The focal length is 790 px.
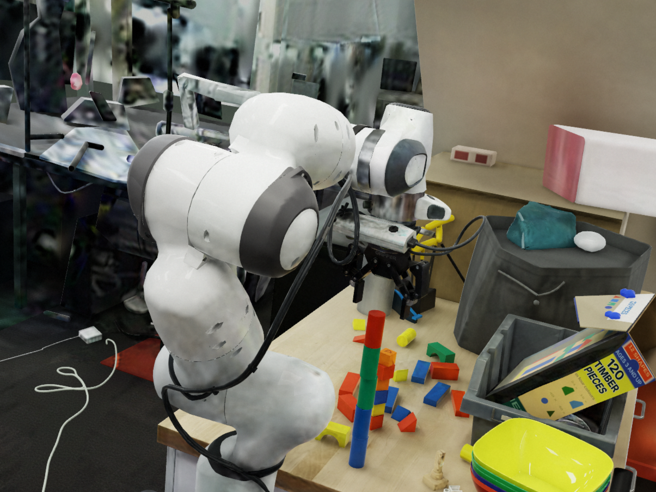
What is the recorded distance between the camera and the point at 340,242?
309.6cm

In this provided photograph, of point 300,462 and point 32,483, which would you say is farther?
point 32,483

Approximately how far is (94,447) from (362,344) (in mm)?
1451

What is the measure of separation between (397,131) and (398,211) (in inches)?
5.52

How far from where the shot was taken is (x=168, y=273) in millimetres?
820

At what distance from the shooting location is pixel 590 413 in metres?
1.45

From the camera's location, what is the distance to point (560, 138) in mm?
2192

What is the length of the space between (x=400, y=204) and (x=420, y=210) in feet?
0.12

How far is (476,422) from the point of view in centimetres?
148.6

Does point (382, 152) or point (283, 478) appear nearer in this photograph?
point (382, 152)

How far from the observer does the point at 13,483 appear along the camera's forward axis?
8.718ft

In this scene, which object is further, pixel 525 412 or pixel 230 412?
pixel 525 412

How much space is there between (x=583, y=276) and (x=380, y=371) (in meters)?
0.54

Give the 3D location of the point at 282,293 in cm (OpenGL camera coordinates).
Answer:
(-18.4, -19.1, -321.7)

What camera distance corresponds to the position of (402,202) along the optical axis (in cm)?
123.3

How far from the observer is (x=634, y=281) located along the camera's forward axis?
1.81 m

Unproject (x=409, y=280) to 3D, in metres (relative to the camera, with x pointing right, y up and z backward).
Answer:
(0.135, -0.056, -1.307)
